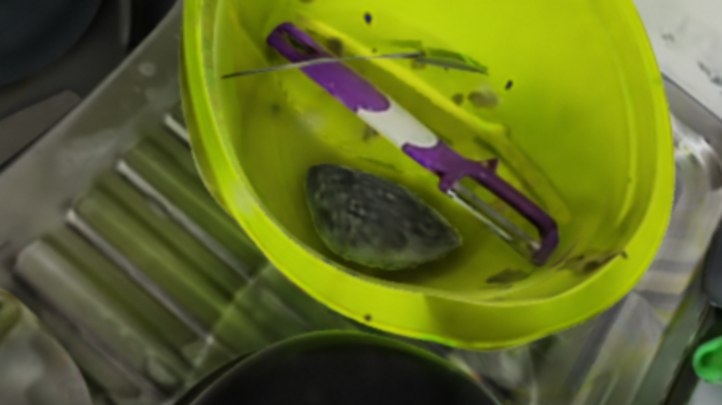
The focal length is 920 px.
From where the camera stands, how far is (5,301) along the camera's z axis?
0.38 metres

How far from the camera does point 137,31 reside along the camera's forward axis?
596 millimetres

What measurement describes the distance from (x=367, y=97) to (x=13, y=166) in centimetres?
17.0

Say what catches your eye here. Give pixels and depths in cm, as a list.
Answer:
- purple peeler (388, 126): 44.9 cm

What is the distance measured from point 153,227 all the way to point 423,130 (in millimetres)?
137

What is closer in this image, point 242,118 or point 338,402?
point 338,402

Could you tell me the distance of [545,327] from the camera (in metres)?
0.37

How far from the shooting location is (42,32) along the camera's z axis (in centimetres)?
56.9

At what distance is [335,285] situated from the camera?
1.137ft

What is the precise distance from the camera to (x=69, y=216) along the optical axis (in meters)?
0.42

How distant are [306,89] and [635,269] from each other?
0.623 feet

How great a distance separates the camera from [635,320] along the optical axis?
1.614 feet

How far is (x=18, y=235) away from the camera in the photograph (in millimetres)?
411

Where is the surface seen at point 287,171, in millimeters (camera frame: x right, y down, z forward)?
(-37, -16, 458)

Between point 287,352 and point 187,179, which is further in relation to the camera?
point 187,179

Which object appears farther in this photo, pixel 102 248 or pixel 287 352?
pixel 102 248

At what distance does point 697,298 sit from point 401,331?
0.23 meters

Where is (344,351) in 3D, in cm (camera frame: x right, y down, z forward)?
(-0.6, 5.5, 35.2)
